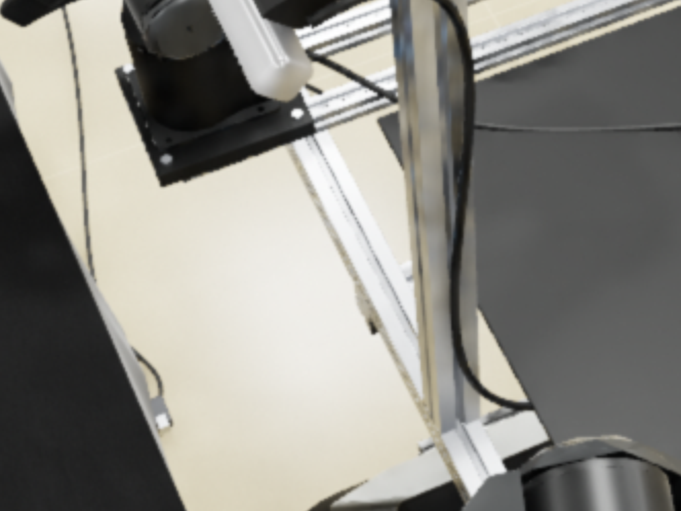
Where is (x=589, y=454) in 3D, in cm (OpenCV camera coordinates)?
(9.4, 7.5, 70.4)

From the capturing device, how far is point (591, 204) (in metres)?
1.343

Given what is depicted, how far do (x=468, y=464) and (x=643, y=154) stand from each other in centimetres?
28.0

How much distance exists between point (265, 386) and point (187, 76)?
85.7cm

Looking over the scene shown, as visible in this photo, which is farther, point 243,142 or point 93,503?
point 243,142

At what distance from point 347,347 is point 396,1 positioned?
4.075 feet

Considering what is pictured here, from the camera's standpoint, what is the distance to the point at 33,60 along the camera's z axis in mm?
2413

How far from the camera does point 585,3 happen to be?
1.431m

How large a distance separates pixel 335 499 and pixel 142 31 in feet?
2.297

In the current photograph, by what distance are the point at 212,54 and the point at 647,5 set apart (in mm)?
358

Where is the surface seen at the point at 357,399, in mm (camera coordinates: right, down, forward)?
(20, 161, 2101)

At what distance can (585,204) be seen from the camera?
1.343 metres

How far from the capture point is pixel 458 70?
0.950 meters

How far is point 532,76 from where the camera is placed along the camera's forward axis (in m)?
1.412

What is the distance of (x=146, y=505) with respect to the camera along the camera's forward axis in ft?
4.078

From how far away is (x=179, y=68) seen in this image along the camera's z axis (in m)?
1.299

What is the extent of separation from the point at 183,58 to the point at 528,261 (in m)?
0.278

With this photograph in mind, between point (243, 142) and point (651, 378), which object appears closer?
point (651, 378)

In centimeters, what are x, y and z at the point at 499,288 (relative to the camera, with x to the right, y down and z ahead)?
(11.1, 2.3, 130.9)

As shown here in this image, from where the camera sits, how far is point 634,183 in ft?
4.429

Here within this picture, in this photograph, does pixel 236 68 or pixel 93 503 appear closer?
pixel 93 503
